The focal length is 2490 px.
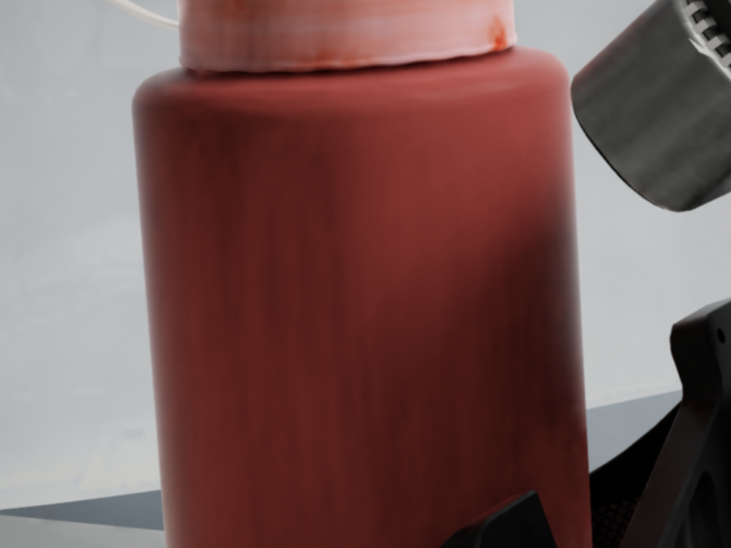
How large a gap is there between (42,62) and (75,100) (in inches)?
0.75

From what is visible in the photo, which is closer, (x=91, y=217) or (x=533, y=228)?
(x=533, y=228)

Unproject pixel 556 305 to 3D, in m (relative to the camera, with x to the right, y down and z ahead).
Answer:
(0.029, 0.005, 0.382)

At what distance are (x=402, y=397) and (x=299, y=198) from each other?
0.109ft

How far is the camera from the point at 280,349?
0.368 metres

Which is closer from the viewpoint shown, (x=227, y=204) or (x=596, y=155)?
(x=227, y=204)

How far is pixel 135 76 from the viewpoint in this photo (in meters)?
0.785

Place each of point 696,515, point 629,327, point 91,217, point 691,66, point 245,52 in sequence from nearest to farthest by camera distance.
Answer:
point 691,66
point 696,515
point 245,52
point 629,327
point 91,217

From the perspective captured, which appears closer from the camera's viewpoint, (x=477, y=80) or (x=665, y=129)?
(x=665, y=129)

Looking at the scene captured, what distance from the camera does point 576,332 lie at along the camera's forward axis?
39.1cm

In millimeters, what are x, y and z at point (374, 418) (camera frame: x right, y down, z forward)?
(1, 21, 368)

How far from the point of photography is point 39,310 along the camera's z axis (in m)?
0.799

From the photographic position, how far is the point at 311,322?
1.201 ft

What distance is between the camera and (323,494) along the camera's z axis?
14.60 inches

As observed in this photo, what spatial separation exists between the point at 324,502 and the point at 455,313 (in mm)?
34

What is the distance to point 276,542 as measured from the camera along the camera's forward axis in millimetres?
375

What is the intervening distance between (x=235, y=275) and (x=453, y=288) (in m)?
0.032

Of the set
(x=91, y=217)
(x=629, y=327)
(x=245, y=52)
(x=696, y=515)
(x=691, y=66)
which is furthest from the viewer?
(x=91, y=217)

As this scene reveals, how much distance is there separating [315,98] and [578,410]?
6.9 cm

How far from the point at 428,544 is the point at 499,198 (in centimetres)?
5.3

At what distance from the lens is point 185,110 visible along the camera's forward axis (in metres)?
0.370

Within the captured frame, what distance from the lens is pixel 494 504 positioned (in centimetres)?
37.5

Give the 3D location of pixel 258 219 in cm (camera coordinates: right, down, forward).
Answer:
(-1.6, -0.8, 36.6)
